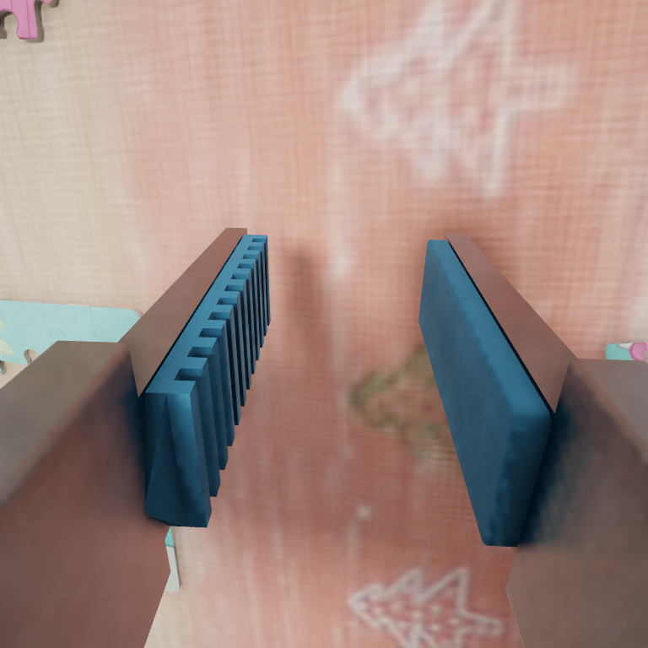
Q1. Camera-to-surface at [297, 480] range? Measure in centimetres.
A1. 14.1

Q2. Please tell me the depth of the surface at [189, 78] as seen from the camera. Measure in centimetres.
A2. 11.0

Q3. Which has more distance from the camera: the surface at [224, 112] or the surface at [229, 242]?
A3. surface at [224, 112]

Q4. If I'm looking through this camera, how far away is the surface at [440, 517]? Measure in centimetres.
A4. 13.4

Q5. Does the surface at [364, 604] appear closer to the camera than the surface at [391, 226] in this picture?
A5. No

